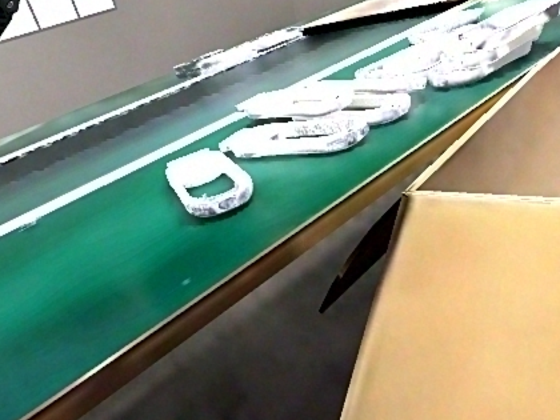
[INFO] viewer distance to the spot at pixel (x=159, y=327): 27.3 cm
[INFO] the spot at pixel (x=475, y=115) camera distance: 48.9 cm
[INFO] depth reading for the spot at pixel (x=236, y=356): 130.8 cm
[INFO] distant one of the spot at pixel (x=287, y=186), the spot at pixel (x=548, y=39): The spot at pixel (x=548, y=39)
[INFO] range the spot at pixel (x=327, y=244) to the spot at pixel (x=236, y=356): 61.1 cm
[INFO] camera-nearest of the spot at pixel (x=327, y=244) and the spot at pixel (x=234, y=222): The spot at pixel (x=234, y=222)
